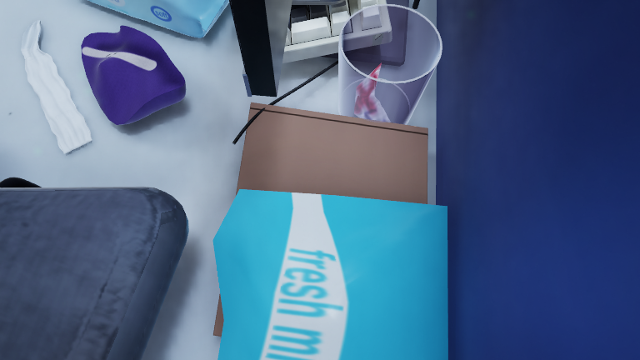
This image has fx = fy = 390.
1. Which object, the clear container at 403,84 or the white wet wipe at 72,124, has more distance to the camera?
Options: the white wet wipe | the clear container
the white wet wipe
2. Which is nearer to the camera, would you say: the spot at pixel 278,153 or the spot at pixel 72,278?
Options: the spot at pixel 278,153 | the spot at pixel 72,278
the spot at pixel 72,278
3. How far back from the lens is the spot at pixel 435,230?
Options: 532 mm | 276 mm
276 mm
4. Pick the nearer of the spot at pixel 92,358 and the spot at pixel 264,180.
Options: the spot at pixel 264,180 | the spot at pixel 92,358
the spot at pixel 92,358
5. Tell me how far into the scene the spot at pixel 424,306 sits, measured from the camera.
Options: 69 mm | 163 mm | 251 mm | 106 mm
251 mm
